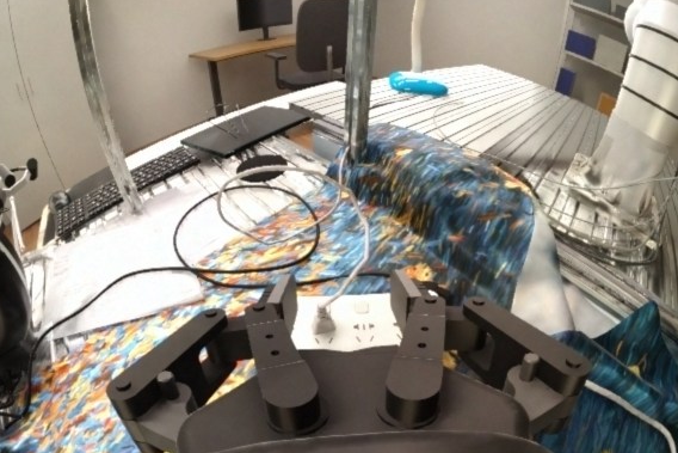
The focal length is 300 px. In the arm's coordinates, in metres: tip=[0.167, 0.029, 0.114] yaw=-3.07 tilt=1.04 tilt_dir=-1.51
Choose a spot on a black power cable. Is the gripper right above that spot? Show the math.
Black power cable: at (45, 332)
Going straight down, the gripper lands at: (344, 393)
Error right in the image ≈ -0.415 m
Error up in the image ≈ 0.016 m
Image right, in the arm's axes = (cos(yaw), sin(yaw)) = (cos(-3.07), sin(-3.07)) = (-0.997, -0.072)
Image up, in the arm's axes = (-sin(yaw), cos(yaw)) = (0.072, -0.997)
Move = error right * image right + error up * image up = -0.415 * (-0.997, -0.072) + 0.016 * (0.072, -0.997) = (0.415, 0.014) m
Goal = tip + move = (0.167, 0.029) + (0.415, 0.014) = (0.582, 0.043) m
Length of the move = sqrt(0.415^2 + 0.014^2) = 0.415 m
Lined up (within 0.02 m)? 0.415 >= 0.02, so no
